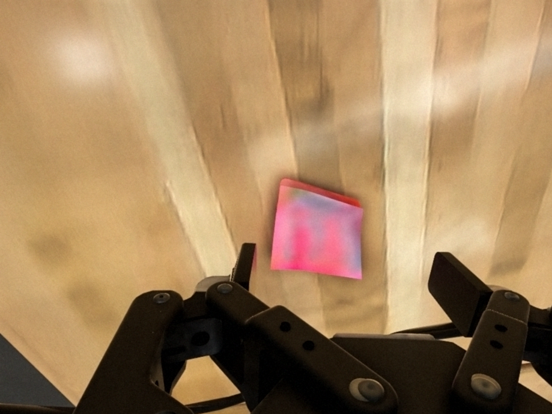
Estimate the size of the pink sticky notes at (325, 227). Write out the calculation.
Physical span ≈ 5.7 cm
Endpoints: (275, 222), (360, 232)
Span in pixels = √((360 − 275)² + (232 − 222)²) = 86 px
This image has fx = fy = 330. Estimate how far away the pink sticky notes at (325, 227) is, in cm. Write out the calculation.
Depth = focal length × physical span / span in pixels = 330 × 5.7 / 86 = 21.9 cm
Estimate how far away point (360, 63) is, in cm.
17.0
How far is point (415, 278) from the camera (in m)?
0.255
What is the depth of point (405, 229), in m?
0.229
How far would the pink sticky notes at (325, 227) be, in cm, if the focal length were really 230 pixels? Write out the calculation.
Depth = focal length × physical span / span in pixels = 230 × 5.7 / 86 = 15.2 cm
